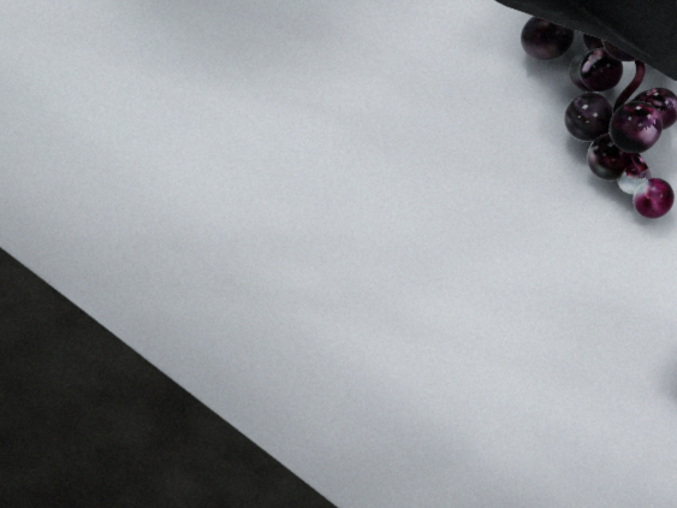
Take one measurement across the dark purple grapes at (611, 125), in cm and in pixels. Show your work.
True size ≈ 3.7 cm
Opposite edges: (564, 122), (664, 129)
Size in the image = √((664 - 564)² + (129 - 122)²) = 100 px
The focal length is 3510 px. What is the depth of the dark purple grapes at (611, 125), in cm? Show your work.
Distance from the camera = focal length · true size / size in the image = 3510 · 3.7 / 100 = 129.9 cm
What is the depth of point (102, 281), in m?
1.207
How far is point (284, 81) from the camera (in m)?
1.251
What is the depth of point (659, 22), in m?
1.034
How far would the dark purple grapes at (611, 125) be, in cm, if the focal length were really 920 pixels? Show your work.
Distance from the camera = focal length · true size / size in the image = 920 · 3.7 / 100 = 34.0 cm
